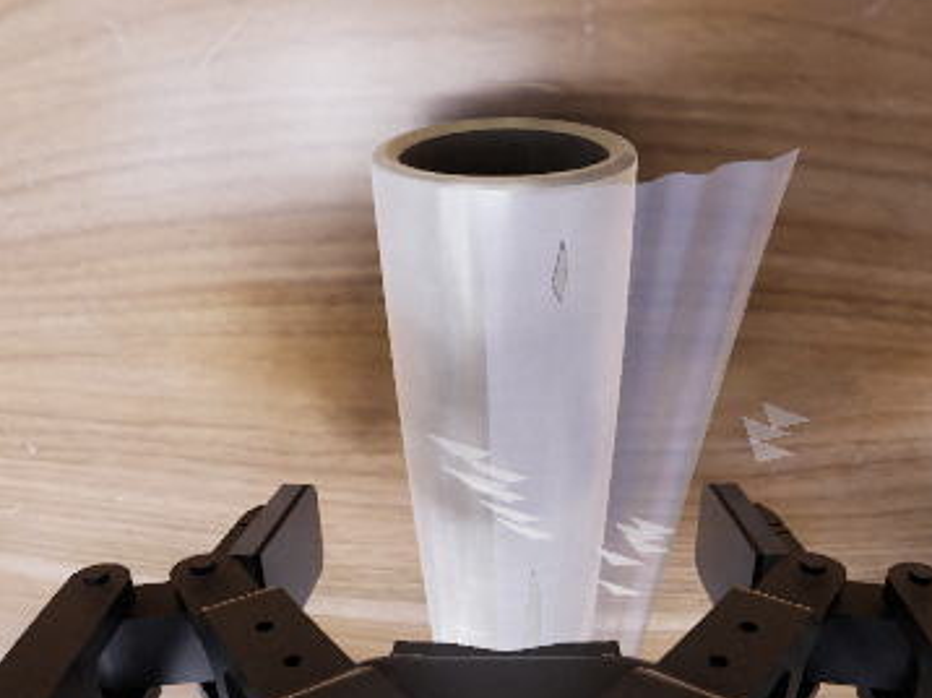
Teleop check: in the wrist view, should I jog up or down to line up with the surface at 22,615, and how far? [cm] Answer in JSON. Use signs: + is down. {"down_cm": 8.4}
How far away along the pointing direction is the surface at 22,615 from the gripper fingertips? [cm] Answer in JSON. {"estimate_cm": 5.8}
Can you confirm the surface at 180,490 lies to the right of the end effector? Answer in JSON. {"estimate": false}
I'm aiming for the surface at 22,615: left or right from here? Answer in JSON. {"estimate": "left"}
